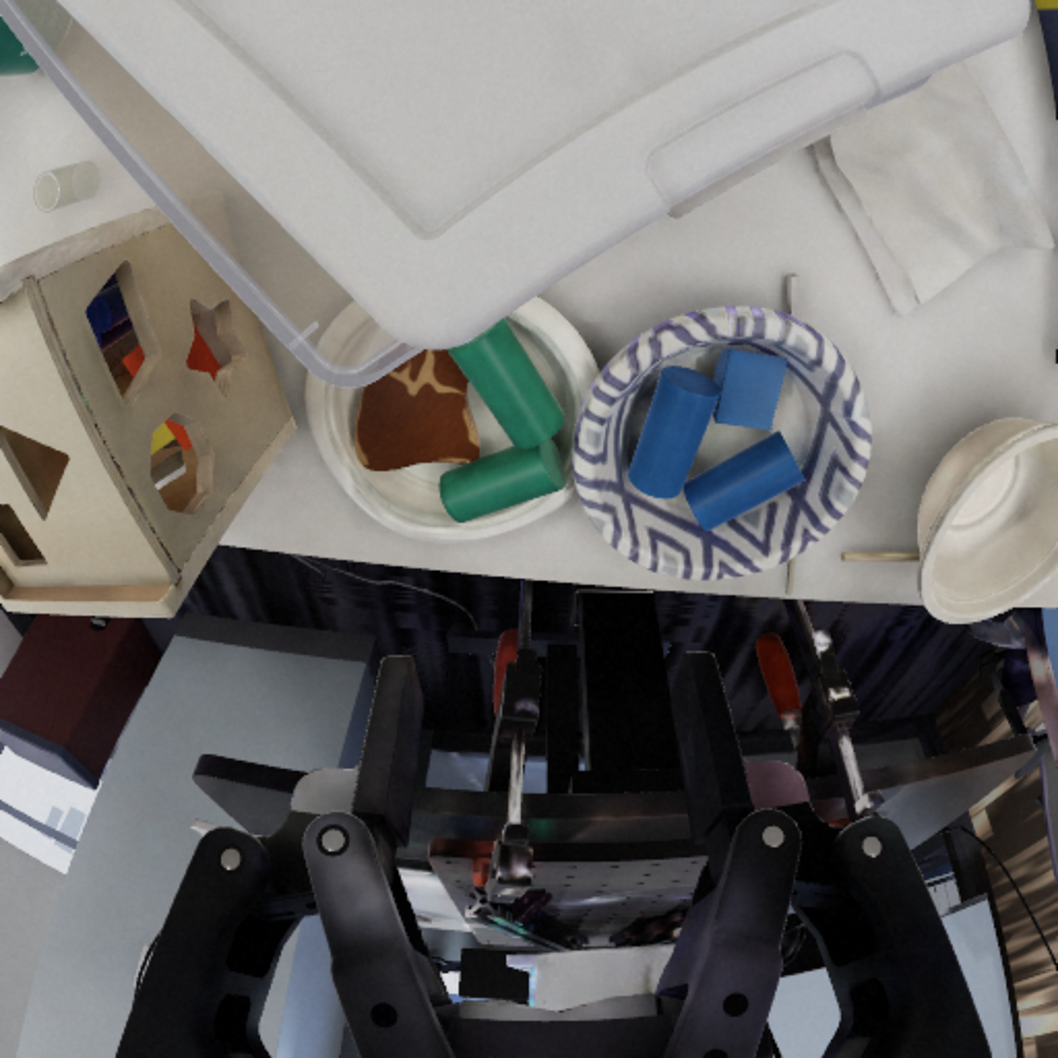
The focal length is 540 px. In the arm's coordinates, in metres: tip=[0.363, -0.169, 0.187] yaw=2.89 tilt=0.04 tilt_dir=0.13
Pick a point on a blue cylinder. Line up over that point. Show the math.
Blue cylinder: at (691, 391)
Going straight down, the gripper lands at: (551, 368)
Offset right in the image ≈ 0.061 m
Offset up in the image ≈ 0.003 m
Image right, in the arm's axes = (cos(yaw), sin(yaw)) = (cos(2.89), sin(2.89)) = (-0.969, 0.249)
Image up, in the arm's axes = (-sin(yaw), cos(yaw)) = (-0.249, -0.969)
Move = offset right * image right + offset up * image up = 0.061 * (-0.969, 0.249) + 0.003 * (-0.249, -0.969) = (-0.060, 0.012) m
Target = tip + move = (0.363, -0.169) + (-0.060, 0.012) = (0.303, -0.157) m
Distance to move = sqrt((-0.060)^2 + 0.012^2) = 0.061 m
Lined up before moving (within 0.02 m)? 0.061 >= 0.02, so no
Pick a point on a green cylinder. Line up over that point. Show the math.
Green cylinder: at (474, 486)
Going straight down, the gripper lands at: (551, 368)
Offset right in the image ≈ -0.037 m
Offset up in the image ≈ -0.055 m
Image right, in the arm's axes = (cos(yaw), sin(yaw)) = (cos(2.89), sin(2.89)) = (-0.969, 0.249)
Image up, in the arm's axes = (-sin(yaw), cos(yaw)) = (-0.249, -0.969)
Move = offset right * image right + offset up * image up = -0.037 * (-0.969, 0.249) + (-0.055) * (-0.249, -0.969) = (0.050, 0.044) m
Target = tip + move = (0.363, -0.169) + (0.050, 0.044) = (0.413, -0.125) m
Distance to move = sqrt(0.050^2 + 0.044^2) = 0.067 m
Lined up before moving (within 0.02 m)? 0.067 >= 0.02, so no
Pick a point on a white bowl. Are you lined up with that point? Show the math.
White bowl: at (1013, 517)
Going straight down, the gripper lands at: (551, 368)
Offset right in the image ≈ 0.337 m
Offset up in the image ≈ -0.071 m
Image right, in the arm's axes = (cos(yaw), sin(yaw)) = (cos(2.89), sin(2.89)) = (-0.969, 0.249)
Image up, in the arm's axes = (-sin(yaw), cos(yaw)) = (-0.249, -0.969)
Move = offset right * image right + offset up * image up = 0.337 * (-0.969, 0.249) + (-0.071) * (-0.249, -0.969) = (-0.309, 0.153) m
Target = tip + move = (0.363, -0.169) + (-0.309, 0.153) = (0.054, -0.016) m
Distance to move = sqrt((-0.309)^2 + 0.153^2) = 0.345 m
Lined up (within 0.02 m)? 0.345 >= 0.02, so no
